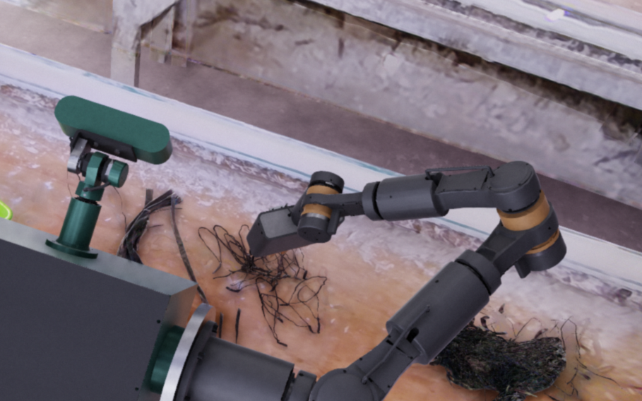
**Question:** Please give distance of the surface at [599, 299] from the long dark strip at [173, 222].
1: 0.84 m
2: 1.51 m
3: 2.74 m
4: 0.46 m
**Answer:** 1

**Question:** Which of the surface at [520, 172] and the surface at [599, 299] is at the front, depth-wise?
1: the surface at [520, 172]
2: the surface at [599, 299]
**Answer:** 1

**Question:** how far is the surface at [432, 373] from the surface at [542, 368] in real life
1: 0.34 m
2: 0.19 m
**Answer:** 2

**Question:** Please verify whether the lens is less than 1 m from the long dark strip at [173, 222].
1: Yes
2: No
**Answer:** 2

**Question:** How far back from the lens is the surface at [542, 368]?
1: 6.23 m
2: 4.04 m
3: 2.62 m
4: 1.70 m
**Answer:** 4

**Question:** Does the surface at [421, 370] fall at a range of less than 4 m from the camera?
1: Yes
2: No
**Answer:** 1

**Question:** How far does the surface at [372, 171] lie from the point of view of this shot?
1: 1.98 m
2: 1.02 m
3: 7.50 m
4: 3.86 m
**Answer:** 1

